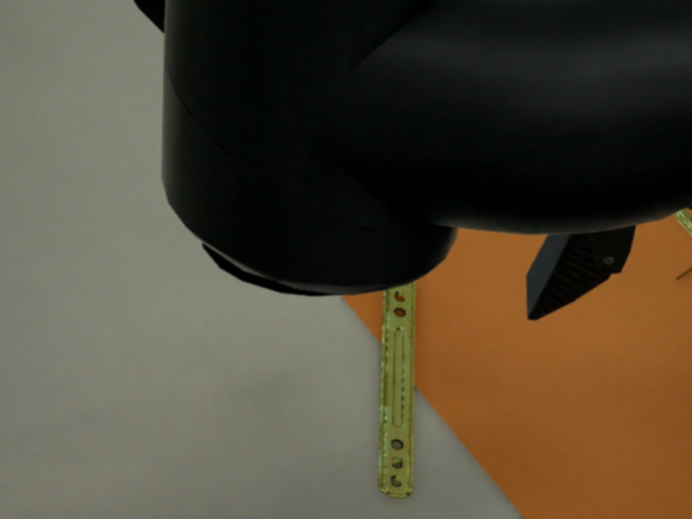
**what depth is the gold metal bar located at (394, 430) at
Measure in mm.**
Somewhere near 1003 millimeters.

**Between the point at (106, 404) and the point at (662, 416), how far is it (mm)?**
It comes to 277 millimeters.

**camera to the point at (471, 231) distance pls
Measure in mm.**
The depth is 1108 millimeters.

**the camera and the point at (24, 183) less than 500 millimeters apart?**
No.

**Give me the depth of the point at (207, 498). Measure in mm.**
Its depth is about 954 millimeters.

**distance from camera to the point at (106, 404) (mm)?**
Roughly 975 millimeters.

